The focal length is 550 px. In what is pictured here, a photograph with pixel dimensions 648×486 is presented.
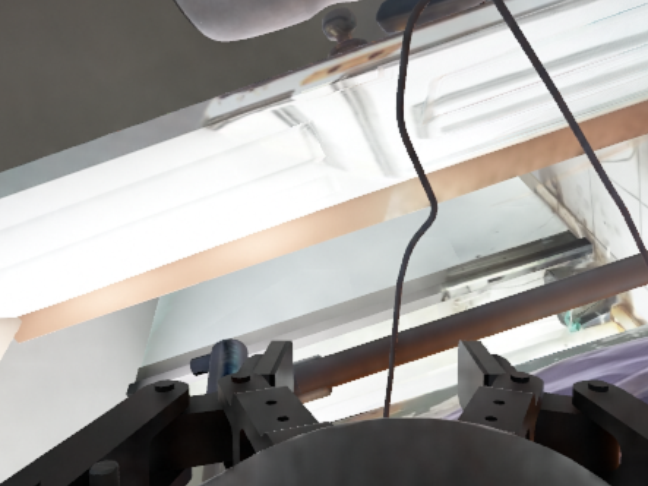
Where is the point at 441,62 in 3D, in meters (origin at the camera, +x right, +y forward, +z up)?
(0.170, 0.792, 0.261)

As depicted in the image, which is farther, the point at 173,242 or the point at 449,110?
the point at 173,242

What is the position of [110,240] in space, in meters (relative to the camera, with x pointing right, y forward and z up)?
(-0.441, 1.180, 0.005)

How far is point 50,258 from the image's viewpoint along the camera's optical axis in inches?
45.78

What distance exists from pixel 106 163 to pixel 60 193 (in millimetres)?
114

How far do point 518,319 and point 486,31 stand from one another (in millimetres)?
559

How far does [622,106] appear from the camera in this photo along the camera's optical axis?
1.422 metres

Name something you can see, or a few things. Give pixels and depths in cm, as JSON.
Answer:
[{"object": "clothes rack", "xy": [637, 273], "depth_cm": 28.7}, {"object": "white panel", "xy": [173, 204], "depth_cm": 107.5}]

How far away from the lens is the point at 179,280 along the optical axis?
164.3 cm

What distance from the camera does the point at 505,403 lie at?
0.116m

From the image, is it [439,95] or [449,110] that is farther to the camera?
[449,110]

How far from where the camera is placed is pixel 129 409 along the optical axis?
0.131m

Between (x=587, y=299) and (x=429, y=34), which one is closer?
(x=587, y=299)

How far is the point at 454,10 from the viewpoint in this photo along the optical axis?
81.5cm

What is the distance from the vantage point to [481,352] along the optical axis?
17.1 cm

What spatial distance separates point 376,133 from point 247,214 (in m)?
0.430

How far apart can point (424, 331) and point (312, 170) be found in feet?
2.844

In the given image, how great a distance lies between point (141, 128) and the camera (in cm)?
78.5
